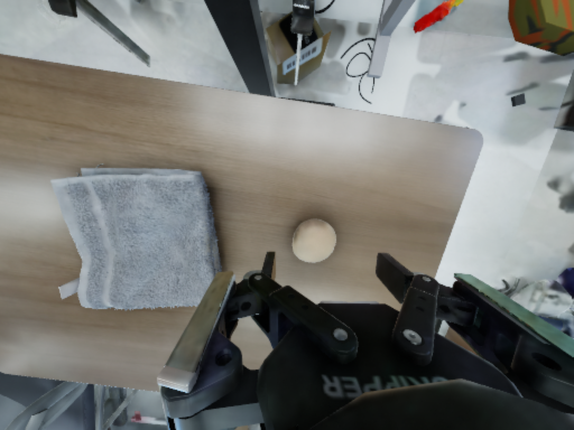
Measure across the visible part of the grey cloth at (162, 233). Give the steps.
True span: about 16.5 cm
Endpoints: (74, 240), (215, 230)
Apparent span = sqrt((215 - 74)^2 + (240 - 230)^2) = 141 px
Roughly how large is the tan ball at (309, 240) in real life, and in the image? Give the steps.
True span: about 4.8 cm
Endpoints: (292, 240), (336, 240)
Apparent span = 336 - 292 = 44 px
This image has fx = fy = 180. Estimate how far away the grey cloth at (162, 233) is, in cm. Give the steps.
Depth = focal length * true span / apparent span = 180 * 16.5 / 141 = 21.1 cm
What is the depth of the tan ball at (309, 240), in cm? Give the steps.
Depth = focal length * true span / apparent span = 180 * 4.8 / 44 = 19.6 cm
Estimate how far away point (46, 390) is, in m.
0.606
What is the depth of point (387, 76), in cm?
79.7
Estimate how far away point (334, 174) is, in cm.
21.0
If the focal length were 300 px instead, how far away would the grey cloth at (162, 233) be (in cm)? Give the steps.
Depth = focal length * true span / apparent span = 300 * 16.5 / 141 = 35.1 cm
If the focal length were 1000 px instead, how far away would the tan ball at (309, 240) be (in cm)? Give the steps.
Depth = focal length * true span / apparent span = 1000 * 4.8 / 44 = 109.1 cm
